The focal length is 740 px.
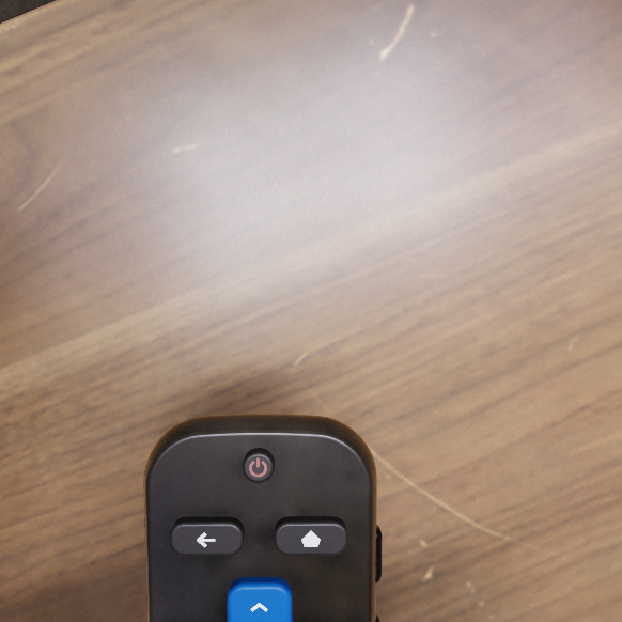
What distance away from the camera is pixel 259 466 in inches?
4.81

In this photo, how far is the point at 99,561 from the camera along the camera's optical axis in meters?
0.274

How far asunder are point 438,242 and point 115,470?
143 millimetres

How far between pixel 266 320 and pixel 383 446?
0.207ft

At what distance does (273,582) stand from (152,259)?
15.8cm

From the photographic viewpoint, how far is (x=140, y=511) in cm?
27.2

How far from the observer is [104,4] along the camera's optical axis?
0.821 feet

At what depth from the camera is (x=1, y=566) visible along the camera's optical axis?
0.273 m

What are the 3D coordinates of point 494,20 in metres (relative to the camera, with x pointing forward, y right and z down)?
(0.255, 0.063, -0.100)

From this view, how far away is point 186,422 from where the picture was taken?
0.128 meters

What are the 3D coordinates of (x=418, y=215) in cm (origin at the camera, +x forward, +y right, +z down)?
(26.2, 3.8, -3.4)

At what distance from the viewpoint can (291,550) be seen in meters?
0.124

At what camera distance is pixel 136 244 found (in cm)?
26.0

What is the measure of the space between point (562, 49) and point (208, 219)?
0.446 feet

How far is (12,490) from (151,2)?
18.0 cm

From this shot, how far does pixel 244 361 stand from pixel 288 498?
0.143 meters

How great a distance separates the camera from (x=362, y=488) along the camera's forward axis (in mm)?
126

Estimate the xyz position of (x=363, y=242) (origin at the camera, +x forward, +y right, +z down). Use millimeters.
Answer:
(262, 19, -24)
